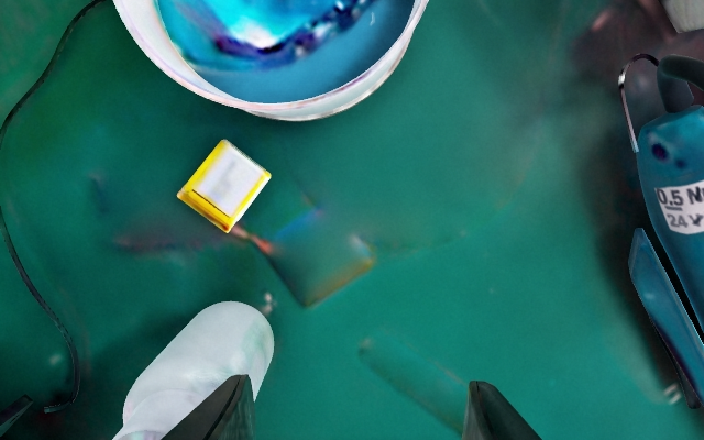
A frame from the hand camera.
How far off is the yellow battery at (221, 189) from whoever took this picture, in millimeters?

212mm

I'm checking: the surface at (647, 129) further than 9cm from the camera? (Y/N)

Y

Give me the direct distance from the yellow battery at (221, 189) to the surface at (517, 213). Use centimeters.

11.1cm

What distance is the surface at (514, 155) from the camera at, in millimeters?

216mm

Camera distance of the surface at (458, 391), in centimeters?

22.8cm

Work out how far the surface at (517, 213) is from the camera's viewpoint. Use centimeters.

21.9cm

